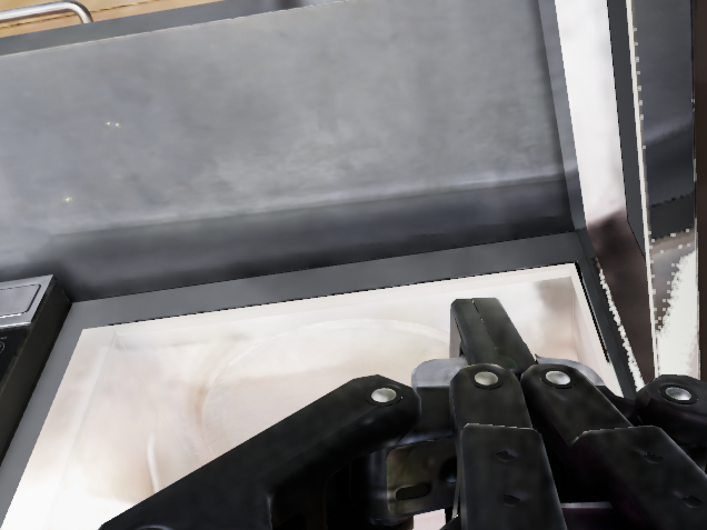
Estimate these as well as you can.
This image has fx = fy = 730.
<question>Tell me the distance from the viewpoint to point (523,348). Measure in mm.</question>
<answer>144</answer>
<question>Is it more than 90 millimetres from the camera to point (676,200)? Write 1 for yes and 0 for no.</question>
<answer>1</answer>
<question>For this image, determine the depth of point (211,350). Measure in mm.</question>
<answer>605</answer>
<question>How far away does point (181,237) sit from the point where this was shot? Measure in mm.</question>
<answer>607</answer>
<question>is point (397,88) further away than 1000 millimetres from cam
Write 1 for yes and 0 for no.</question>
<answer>0</answer>
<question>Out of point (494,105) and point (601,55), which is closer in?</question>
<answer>point (601,55)</answer>
